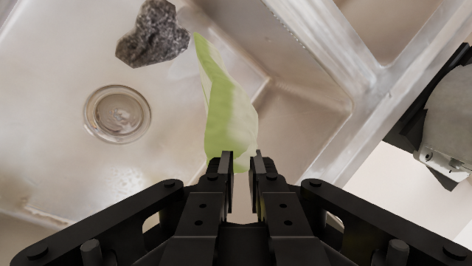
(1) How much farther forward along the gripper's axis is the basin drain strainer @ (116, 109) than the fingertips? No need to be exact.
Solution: 34 cm
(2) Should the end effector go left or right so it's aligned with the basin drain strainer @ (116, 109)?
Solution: left
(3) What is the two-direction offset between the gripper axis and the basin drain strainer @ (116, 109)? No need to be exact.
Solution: left: 24 cm and down: 3 cm
